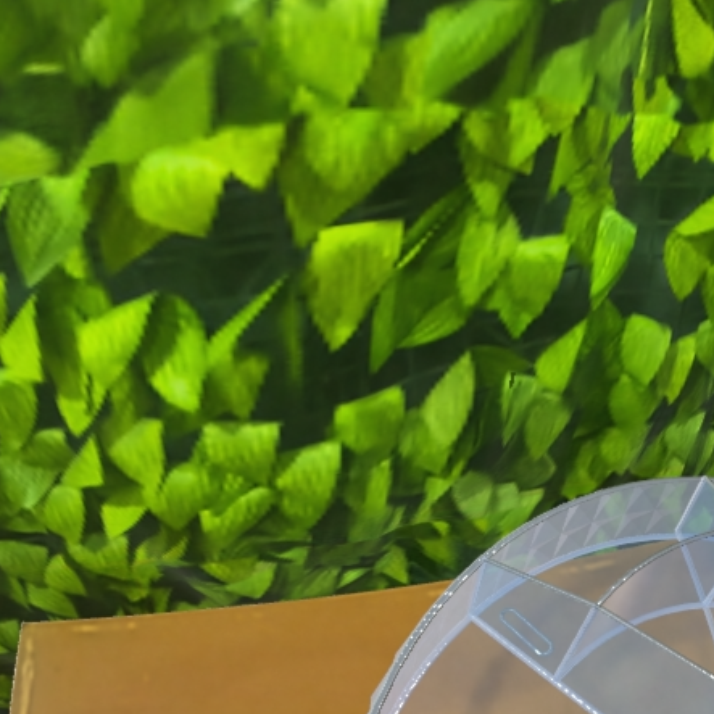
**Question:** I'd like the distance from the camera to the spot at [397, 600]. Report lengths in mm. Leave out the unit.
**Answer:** 246

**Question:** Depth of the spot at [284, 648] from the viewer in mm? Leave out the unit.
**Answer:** 225

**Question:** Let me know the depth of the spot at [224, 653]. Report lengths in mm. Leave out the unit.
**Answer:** 221

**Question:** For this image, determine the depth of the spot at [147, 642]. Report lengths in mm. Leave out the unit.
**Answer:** 223

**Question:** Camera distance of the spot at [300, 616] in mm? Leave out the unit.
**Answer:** 238

